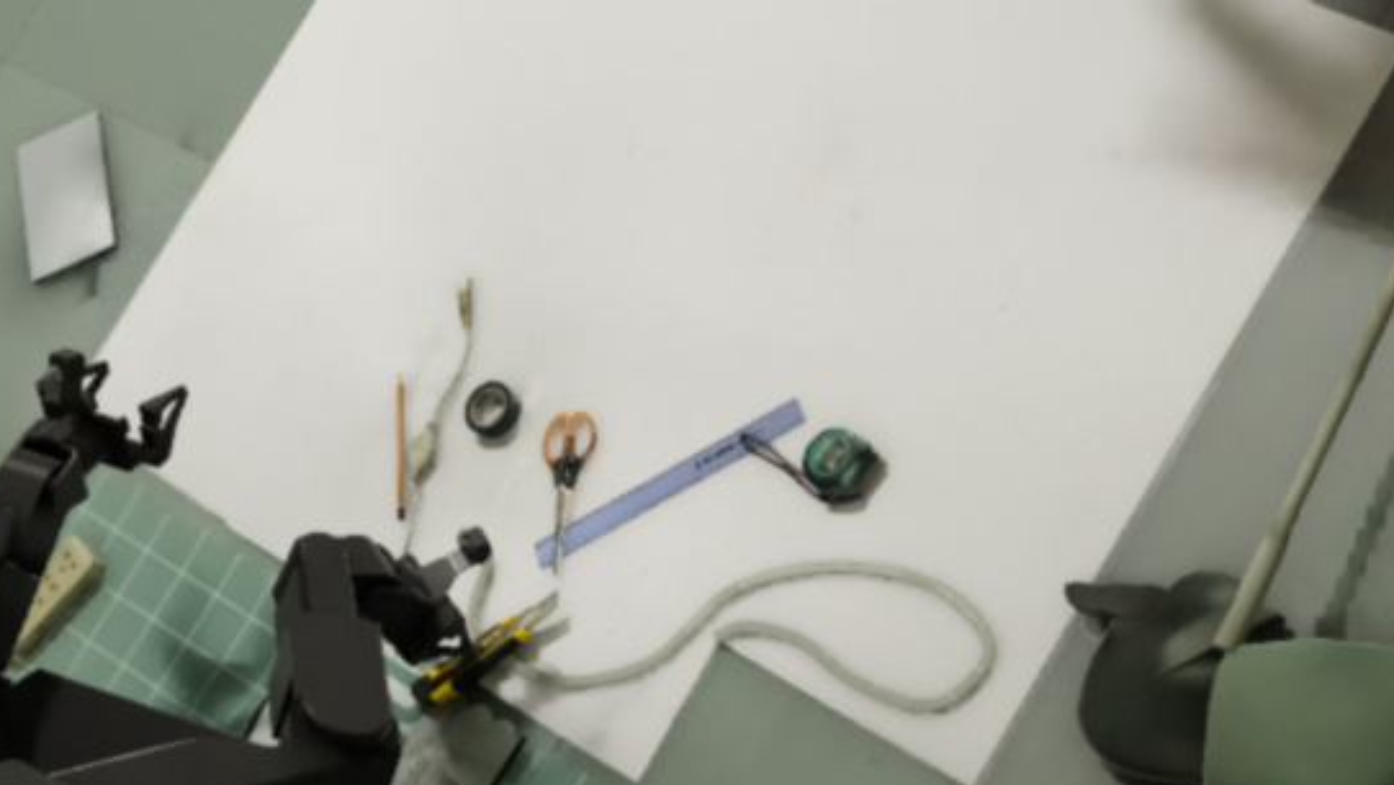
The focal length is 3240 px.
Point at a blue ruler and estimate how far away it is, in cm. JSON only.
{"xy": [731, 443], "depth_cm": 319.4}
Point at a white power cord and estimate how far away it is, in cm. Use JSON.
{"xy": [428, 446], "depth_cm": 337.3}
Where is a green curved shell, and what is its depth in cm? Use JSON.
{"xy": [1351, 727], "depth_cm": 272.1}
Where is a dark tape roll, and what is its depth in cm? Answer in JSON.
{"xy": [492, 431], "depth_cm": 333.0}
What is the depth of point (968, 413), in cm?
307.0
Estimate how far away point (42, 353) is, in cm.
373.1
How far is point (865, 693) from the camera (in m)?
3.027
